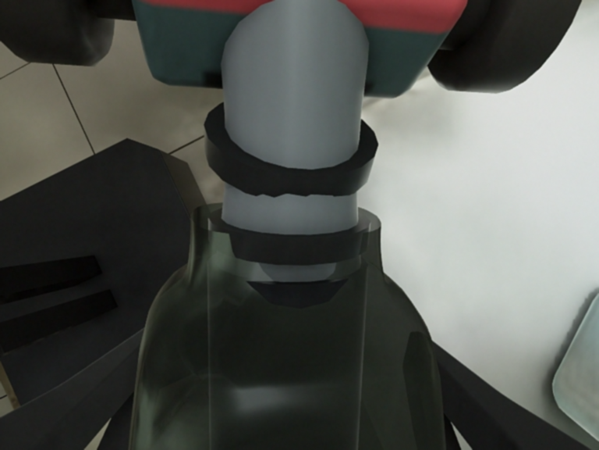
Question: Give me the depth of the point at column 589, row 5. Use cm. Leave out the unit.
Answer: 24.2

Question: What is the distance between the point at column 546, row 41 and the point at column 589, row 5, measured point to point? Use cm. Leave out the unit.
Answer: 24.0

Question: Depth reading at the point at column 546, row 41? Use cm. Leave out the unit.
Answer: 7.3

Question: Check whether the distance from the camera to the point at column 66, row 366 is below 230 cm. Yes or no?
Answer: Yes

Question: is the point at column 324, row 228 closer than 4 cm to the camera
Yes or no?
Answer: No

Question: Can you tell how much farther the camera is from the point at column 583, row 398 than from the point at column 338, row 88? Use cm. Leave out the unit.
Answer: 14.9

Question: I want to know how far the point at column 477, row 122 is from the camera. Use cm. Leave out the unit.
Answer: 25.2

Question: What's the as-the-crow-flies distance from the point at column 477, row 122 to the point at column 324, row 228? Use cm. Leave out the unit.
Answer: 22.3

